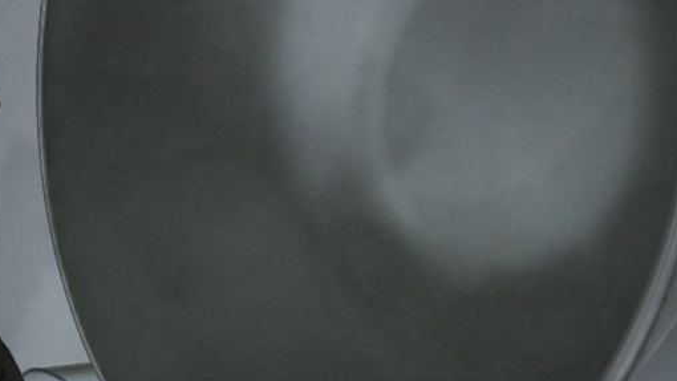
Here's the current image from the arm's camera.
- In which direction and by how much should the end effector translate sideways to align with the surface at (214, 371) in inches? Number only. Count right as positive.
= -2.0
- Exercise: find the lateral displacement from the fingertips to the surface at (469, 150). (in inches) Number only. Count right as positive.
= +1.0
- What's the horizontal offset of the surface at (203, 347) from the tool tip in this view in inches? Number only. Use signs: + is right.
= -2.2
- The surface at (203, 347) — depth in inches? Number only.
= 11.0
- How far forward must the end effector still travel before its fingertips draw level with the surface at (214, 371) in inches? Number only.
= 3.8
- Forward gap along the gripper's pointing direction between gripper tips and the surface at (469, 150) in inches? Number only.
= 5.7
